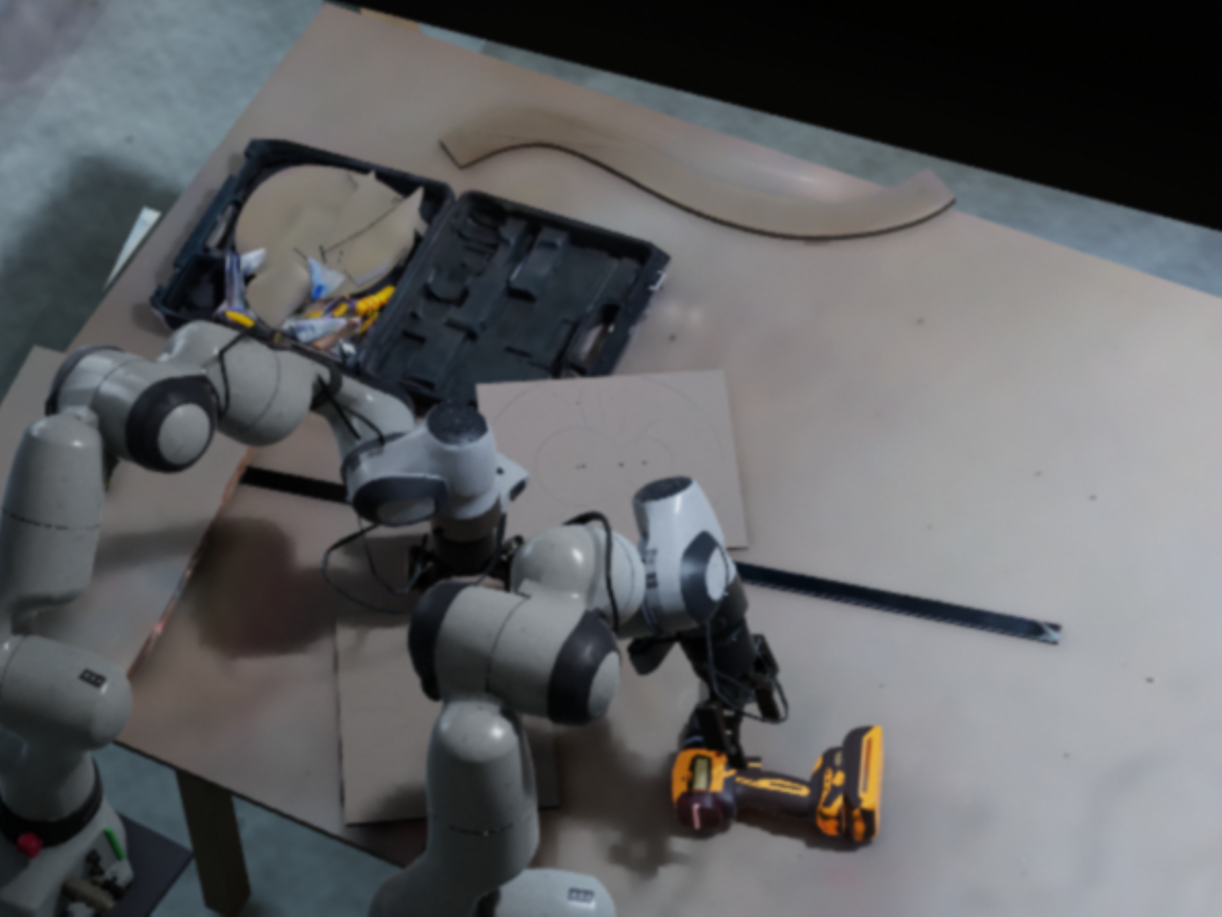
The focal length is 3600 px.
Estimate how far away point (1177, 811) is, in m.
4.186
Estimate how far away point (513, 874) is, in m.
3.615
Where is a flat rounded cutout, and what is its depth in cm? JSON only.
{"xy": [283, 296], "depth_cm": 473.2}
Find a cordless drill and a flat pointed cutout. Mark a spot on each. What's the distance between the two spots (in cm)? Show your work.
Cordless drill: at (839, 805), depth ≈ 414.5 cm
Flat pointed cutout: at (402, 224), depth ≈ 480.0 cm
Difference across the image ≈ 85.4 cm
Depth difference = 480.0 − 414.5 = 65.5 cm
Straight-line distance = √(difference across the image² + depth difference²) = √(85.4² + 65.5²) = 107.6 cm
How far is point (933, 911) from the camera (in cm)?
412.2
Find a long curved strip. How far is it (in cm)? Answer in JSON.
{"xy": [630, 156], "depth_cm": 490.4}
